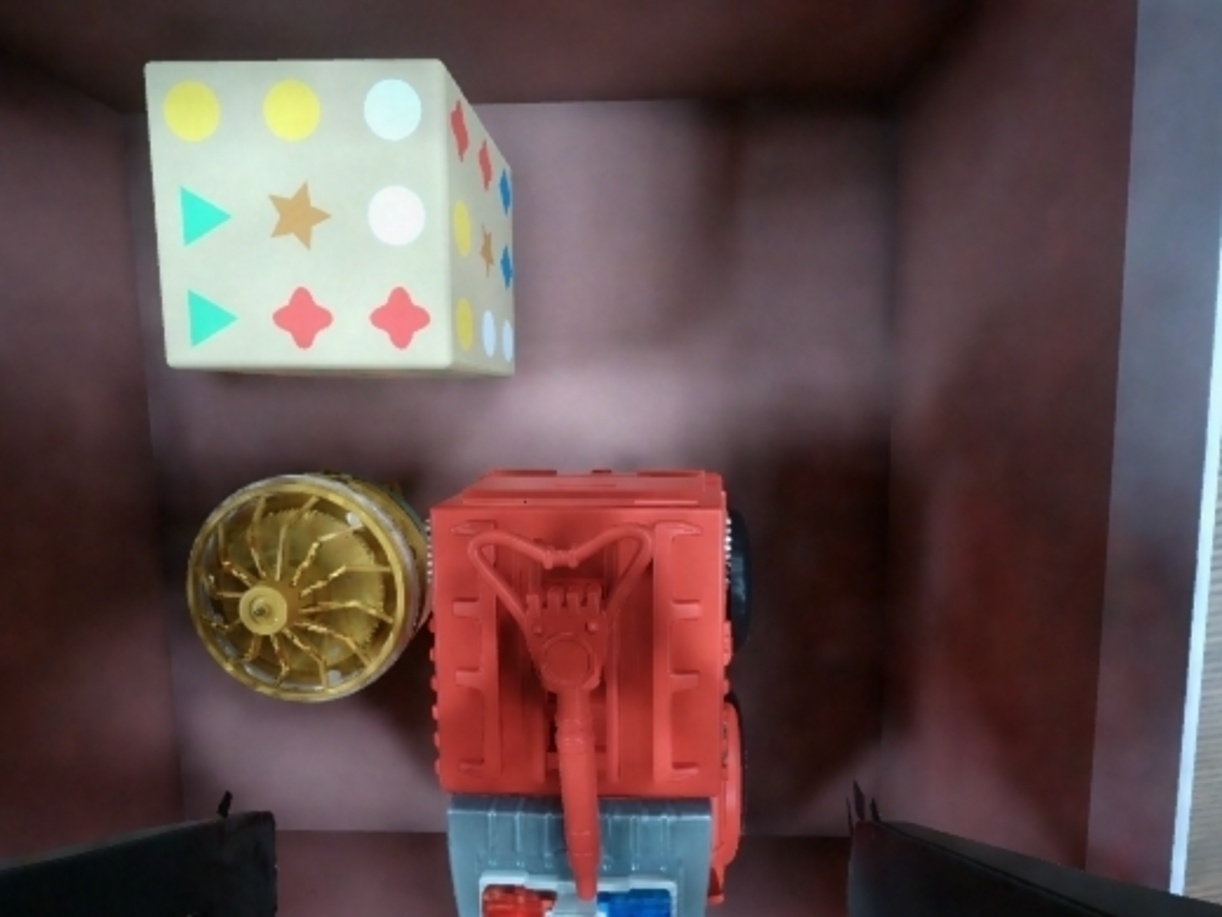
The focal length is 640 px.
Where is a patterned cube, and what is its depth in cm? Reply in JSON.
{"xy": [365, 262], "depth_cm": 10.6}
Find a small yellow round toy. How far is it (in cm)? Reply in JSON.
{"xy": [299, 617], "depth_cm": 13.2}
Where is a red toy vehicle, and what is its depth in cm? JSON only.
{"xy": [633, 715], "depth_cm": 9.6}
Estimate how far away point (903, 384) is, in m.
0.147
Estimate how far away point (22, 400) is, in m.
0.130
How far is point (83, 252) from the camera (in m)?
0.143
